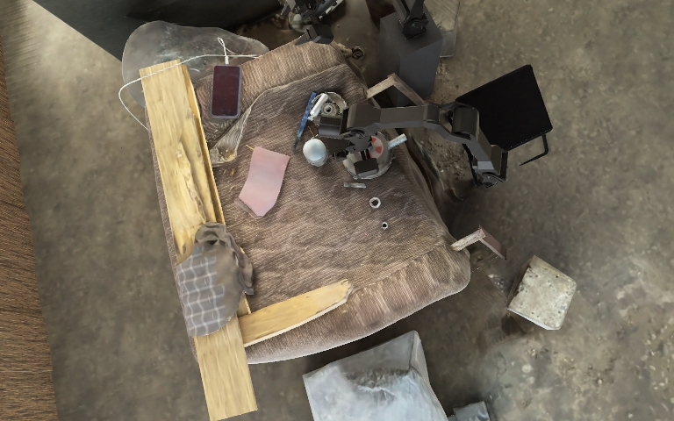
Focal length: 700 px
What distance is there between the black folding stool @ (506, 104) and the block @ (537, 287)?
0.58 m

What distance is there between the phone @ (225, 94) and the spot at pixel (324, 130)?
0.40 m

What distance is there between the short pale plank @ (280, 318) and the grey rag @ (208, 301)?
0.19 m

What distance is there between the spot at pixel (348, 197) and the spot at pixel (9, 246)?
1.25 m

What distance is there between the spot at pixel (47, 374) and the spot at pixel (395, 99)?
1.53 m

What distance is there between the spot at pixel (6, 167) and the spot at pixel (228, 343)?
1.30 m

